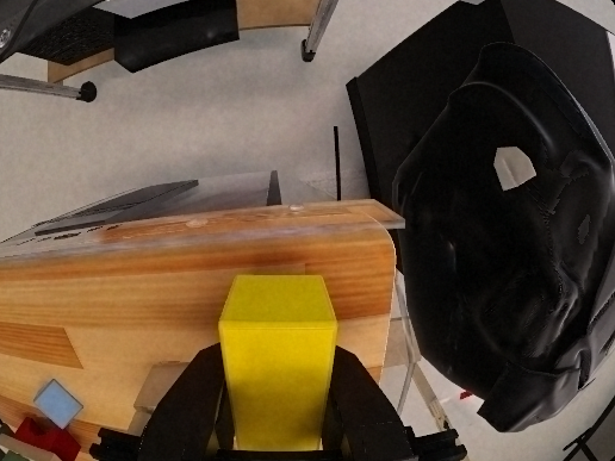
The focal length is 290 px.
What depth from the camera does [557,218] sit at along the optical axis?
5.24 inches

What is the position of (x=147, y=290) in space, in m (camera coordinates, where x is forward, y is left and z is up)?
(0.108, 0.069, -0.025)

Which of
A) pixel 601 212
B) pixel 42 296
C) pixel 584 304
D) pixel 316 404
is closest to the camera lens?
pixel 316 404

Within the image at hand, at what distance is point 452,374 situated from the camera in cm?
32.6

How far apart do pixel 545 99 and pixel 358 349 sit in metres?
0.195

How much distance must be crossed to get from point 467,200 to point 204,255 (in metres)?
0.229

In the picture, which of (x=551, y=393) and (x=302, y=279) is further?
(x=551, y=393)

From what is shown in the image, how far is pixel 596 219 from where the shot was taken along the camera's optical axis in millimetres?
127

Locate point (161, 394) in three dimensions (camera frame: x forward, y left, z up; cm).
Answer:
(9.9, 6.3, -7.1)

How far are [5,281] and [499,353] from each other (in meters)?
0.375

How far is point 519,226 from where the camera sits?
17.4 cm

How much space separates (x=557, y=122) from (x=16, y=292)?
1.155 feet

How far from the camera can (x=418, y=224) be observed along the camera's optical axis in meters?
0.360

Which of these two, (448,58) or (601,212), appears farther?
(448,58)

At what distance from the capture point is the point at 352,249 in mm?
113

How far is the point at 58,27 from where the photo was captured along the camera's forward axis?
218 mm

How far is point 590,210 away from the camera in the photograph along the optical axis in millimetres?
128

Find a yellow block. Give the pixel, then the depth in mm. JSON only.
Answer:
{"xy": [294, 373], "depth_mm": 68}
